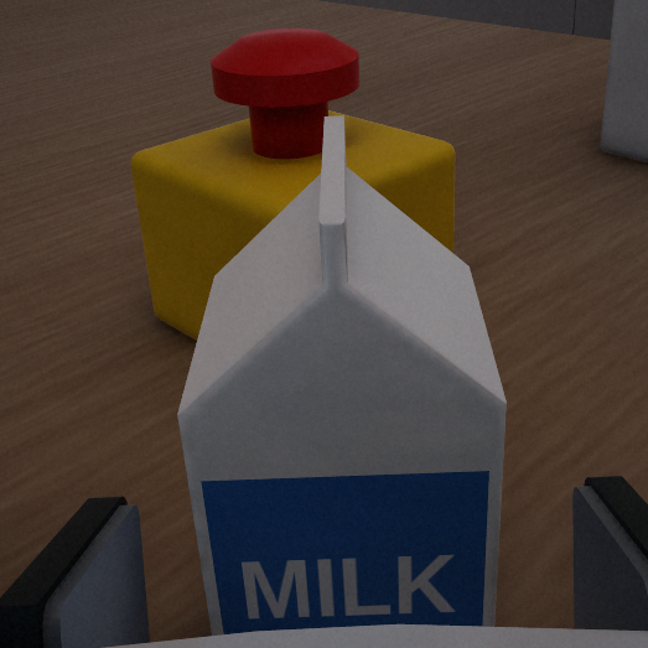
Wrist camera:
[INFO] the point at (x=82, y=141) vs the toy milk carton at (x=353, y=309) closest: toy milk carton at (x=353, y=309)
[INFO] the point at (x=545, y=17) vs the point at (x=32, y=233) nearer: point at (x=32, y=233)
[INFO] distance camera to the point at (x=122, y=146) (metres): 0.452
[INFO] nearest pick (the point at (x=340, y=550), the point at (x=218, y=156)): point at (x=340, y=550)
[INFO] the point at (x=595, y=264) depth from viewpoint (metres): 0.315
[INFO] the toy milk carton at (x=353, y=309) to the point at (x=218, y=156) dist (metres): 0.160
